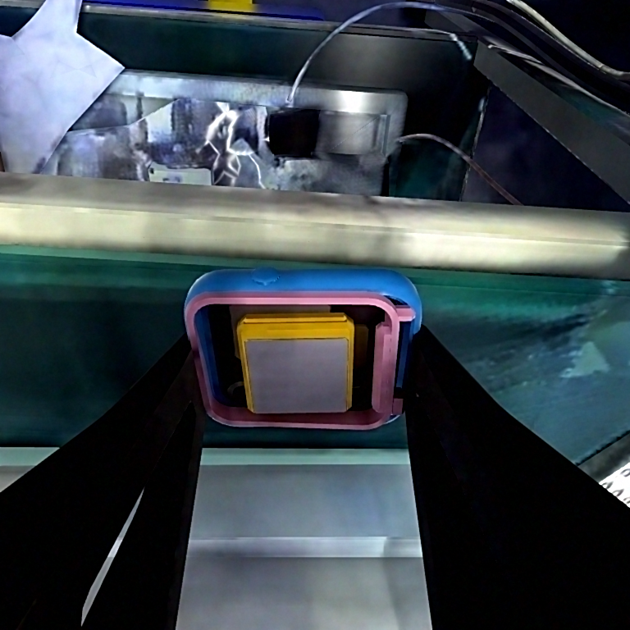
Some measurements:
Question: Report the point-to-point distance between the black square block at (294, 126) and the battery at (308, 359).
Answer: Around 17.5 inches, point to point.

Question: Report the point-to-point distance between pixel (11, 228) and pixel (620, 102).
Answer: Around 6.3 inches, point to point.

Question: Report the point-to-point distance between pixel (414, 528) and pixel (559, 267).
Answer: Around 3.6 inches, point to point.

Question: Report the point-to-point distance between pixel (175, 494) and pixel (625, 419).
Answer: Around 6.7 inches, point to point.

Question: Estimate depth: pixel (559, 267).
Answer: About 6.4 inches.

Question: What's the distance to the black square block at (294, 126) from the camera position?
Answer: Depth: 19.8 inches.

